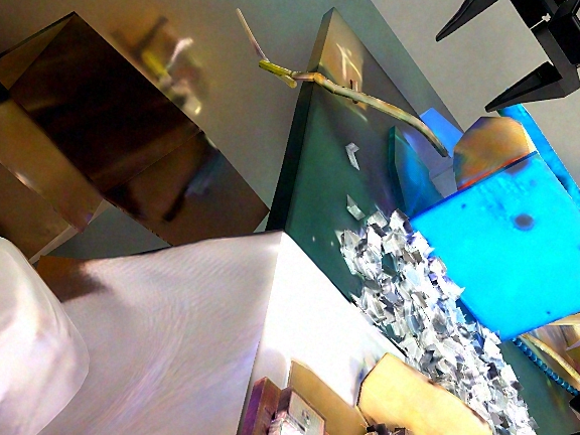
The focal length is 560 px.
A string stretched from the surface at (96, 309) to the surface at (129, 280) would measure 4.1 centimetres.
The camera depth at the surface at (129, 86) is 104.2 centimetres.
The surface at (158, 148) sits 111.6 centimetres from the camera.
Looking through the camera, the surface at (129, 280) is about 50.1 centimetres away.
Along the optical axis, the surface at (357, 43) is offset behind the surface at (96, 309) by 63.2 centimetres.
Measured from the camera, the surface at (342, 233) is 59.0 centimetres away.
The surface at (329, 422) lies at roughly 39.5 centimetres from the camera.
